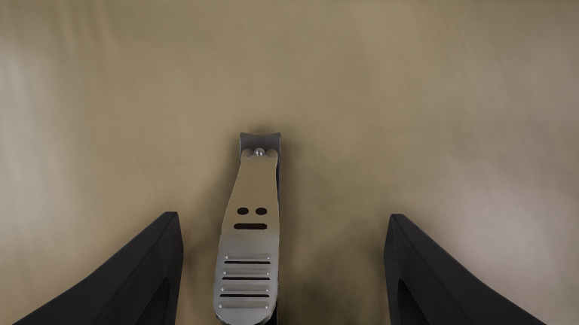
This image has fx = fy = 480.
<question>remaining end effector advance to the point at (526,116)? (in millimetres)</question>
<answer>~28 mm.</answer>
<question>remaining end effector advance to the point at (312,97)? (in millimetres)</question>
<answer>~31 mm.</answer>
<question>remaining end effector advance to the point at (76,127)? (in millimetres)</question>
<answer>~25 mm.</answer>
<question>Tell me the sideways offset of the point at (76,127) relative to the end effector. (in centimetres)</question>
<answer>Left: 5.4 cm.</answer>
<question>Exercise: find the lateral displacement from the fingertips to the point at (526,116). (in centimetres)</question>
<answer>Right: 6.5 cm.</answer>
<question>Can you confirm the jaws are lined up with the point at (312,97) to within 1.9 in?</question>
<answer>Yep.</answer>
